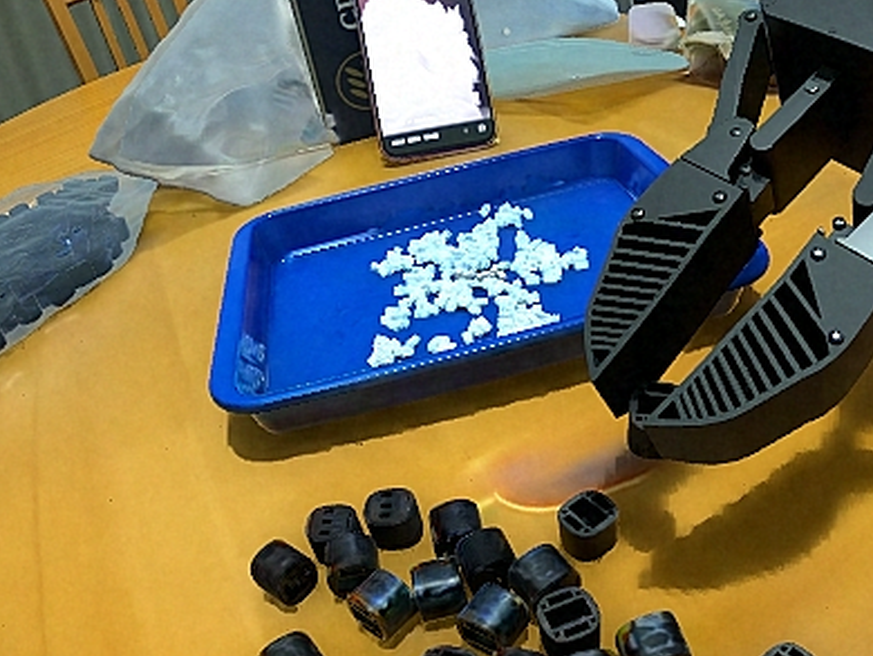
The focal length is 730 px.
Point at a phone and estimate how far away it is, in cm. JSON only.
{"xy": [426, 45], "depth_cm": 46.0}
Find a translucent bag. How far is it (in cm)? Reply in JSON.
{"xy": [238, 113], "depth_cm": 48.9}
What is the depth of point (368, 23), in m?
0.458
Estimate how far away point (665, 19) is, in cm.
60.8
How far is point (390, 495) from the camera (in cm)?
21.4
